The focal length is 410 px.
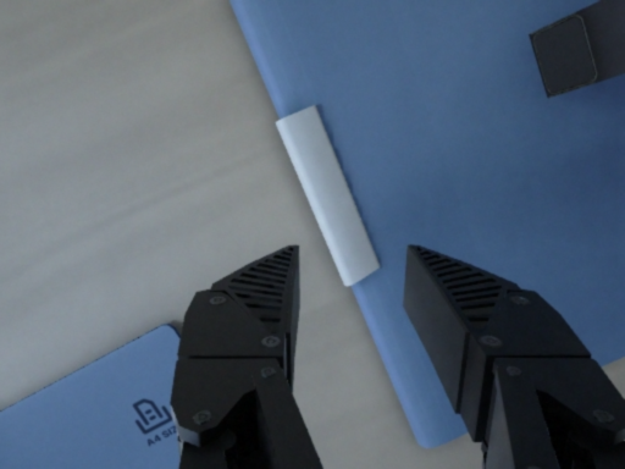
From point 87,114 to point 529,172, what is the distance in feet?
0.746

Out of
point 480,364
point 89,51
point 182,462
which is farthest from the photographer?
point 89,51

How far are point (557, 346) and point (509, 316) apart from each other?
0.015m

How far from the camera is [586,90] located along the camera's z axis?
0.211 metres

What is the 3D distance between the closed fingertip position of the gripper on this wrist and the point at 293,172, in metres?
0.071

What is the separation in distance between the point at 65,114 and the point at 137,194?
5.1 centimetres

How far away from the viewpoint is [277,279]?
0.131 meters

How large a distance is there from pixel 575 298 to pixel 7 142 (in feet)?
1.019

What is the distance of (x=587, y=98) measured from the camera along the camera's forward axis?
0.694 feet

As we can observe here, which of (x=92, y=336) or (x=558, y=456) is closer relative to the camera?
(x=558, y=456)

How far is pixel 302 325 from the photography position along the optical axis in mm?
228

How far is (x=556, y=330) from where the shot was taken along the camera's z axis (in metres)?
0.102

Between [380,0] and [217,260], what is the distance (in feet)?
0.499

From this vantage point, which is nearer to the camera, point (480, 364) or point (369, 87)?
point (480, 364)

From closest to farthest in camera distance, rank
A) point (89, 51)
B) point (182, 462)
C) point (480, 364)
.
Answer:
point (182, 462) < point (480, 364) < point (89, 51)

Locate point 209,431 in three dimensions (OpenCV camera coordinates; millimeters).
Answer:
(-18, 34, 71)

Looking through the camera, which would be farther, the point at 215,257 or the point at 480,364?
the point at 215,257

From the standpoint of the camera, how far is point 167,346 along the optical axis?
0.723ft

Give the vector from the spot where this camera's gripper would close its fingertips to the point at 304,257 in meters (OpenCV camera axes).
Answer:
(-0.021, -0.004, 0.053)

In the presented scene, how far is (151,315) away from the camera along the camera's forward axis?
222mm

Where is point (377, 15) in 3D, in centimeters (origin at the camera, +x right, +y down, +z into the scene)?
(3.1, -10.5, 19.6)

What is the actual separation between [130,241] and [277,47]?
123mm

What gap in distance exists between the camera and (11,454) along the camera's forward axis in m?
0.227

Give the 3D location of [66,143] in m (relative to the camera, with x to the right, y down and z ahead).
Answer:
(-0.122, -0.045, 0.203)

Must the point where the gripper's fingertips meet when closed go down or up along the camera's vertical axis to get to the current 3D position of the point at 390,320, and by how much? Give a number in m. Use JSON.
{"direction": "down", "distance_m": 0.030}

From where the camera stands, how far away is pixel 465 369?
104 millimetres

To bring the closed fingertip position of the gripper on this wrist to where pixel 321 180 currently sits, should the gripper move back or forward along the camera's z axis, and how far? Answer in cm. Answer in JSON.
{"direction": "forward", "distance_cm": 3.4}
